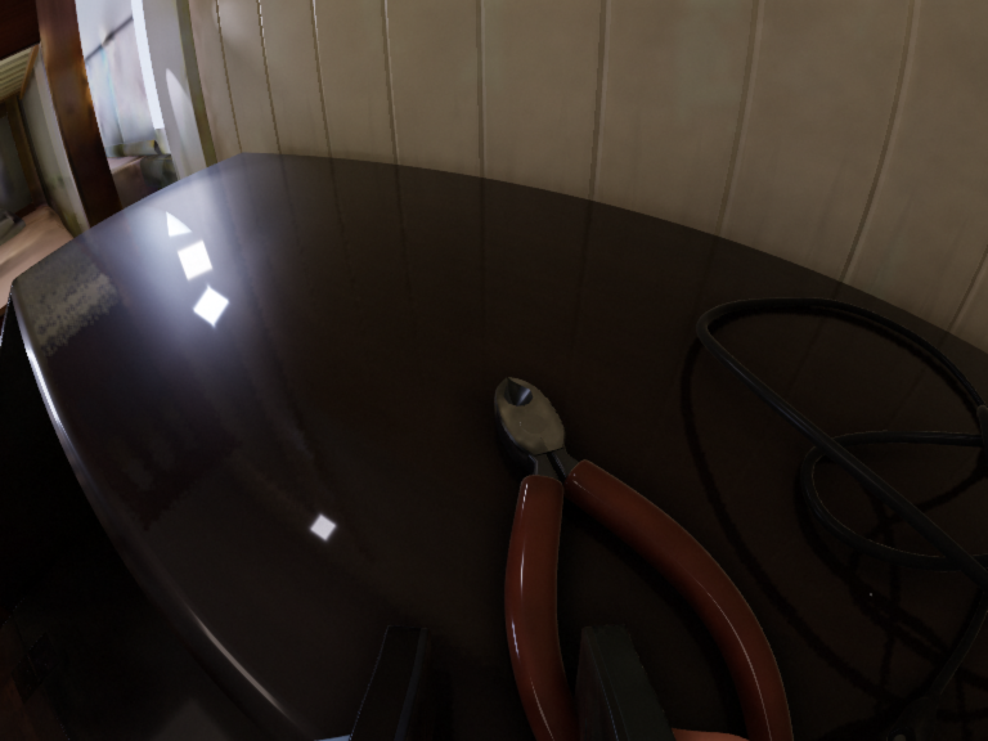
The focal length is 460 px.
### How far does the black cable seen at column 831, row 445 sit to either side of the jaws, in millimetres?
For the black cable seen at column 831, row 445: 73 mm to the right.

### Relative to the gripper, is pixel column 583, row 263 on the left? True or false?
false

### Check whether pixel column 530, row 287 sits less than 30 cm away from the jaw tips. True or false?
true

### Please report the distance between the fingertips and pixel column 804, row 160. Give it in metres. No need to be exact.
I'd put it at 0.26 m.

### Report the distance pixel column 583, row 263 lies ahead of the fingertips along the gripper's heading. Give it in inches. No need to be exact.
5 in or so.

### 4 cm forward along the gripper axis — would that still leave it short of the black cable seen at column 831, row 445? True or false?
false

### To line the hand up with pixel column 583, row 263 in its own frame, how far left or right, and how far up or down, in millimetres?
To center pixel column 583, row 263 on the tool axis, the gripper moves 37 mm to the right and 88 mm up.

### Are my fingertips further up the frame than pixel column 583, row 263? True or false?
False.

